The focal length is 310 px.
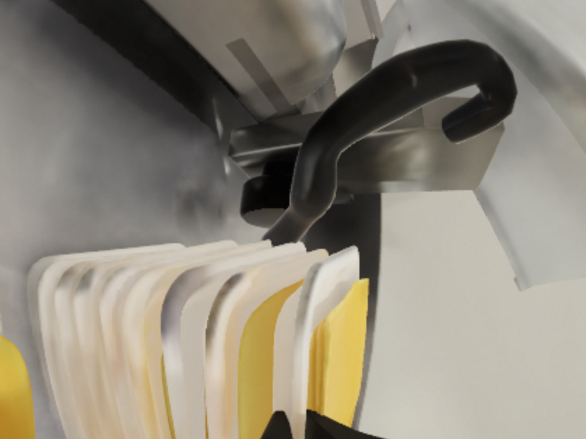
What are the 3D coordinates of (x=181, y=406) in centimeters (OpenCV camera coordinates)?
(-3.4, 6.1, 8.4)

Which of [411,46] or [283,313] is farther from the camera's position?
[411,46]

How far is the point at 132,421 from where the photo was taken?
0.094 metres

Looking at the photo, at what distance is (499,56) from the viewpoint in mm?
122

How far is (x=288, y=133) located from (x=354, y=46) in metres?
0.158

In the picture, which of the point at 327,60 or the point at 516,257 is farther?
the point at 516,257

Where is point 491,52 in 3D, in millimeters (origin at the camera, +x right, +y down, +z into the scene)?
(104, -82, 120)

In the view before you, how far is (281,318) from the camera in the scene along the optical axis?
0.313 feet

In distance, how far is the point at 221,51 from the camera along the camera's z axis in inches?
6.68

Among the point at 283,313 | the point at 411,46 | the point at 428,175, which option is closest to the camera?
the point at 283,313

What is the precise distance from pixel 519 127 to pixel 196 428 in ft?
0.861

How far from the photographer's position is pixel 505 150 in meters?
0.218

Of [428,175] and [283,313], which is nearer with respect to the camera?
[283,313]

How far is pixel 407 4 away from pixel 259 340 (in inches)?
11.28

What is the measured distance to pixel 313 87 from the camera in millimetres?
207

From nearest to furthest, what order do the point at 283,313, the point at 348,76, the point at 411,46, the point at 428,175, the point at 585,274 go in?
the point at 283,313 < the point at 585,274 < the point at 428,175 < the point at 411,46 < the point at 348,76

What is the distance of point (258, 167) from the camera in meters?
0.283

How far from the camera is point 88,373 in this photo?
0.306ft

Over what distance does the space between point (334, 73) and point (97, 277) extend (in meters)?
0.327

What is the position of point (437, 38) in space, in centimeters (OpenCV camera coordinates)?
(13.0, -15.3, 21.8)

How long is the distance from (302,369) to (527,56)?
7.04 inches

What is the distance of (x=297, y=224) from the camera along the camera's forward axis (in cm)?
16.0
